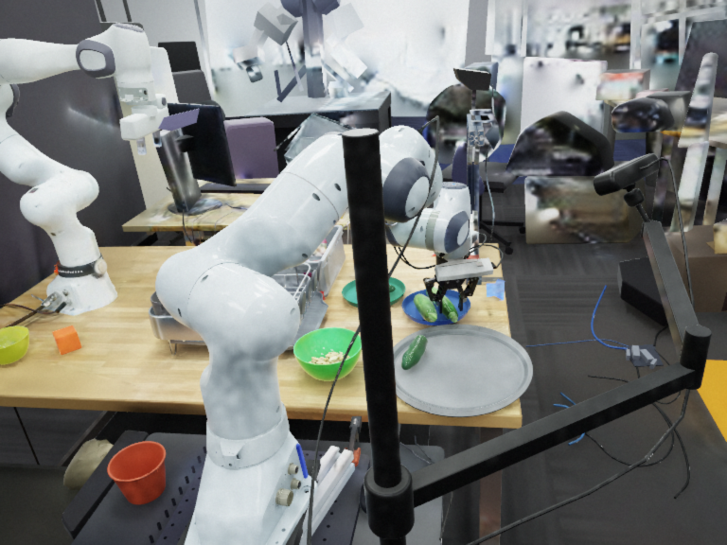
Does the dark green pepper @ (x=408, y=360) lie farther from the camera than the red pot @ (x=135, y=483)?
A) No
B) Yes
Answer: B
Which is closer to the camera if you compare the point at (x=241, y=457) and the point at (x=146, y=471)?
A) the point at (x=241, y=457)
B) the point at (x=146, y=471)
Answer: A
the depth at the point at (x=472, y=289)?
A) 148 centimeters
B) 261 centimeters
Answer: A
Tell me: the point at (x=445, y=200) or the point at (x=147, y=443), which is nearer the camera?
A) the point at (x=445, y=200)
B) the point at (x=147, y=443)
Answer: B
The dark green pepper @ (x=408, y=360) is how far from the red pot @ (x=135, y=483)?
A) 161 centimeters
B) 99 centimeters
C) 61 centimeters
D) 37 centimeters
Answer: C
